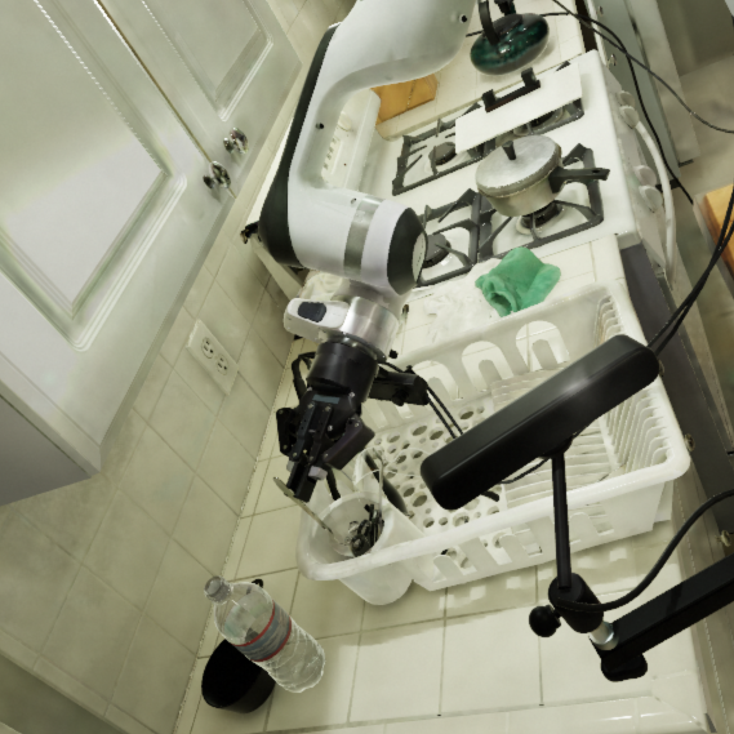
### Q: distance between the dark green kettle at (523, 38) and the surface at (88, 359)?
Estimated: 158.3cm.

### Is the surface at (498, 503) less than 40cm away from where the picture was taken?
no

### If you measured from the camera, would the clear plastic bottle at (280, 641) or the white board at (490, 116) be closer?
It looks like the clear plastic bottle is nearer.

